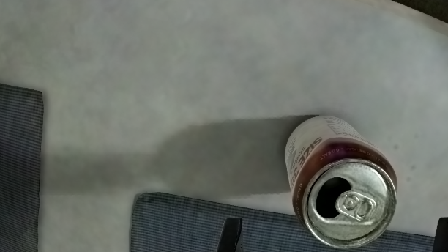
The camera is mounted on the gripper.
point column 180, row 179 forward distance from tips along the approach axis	16 cm
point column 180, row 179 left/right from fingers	left 11 cm
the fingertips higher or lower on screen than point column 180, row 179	lower
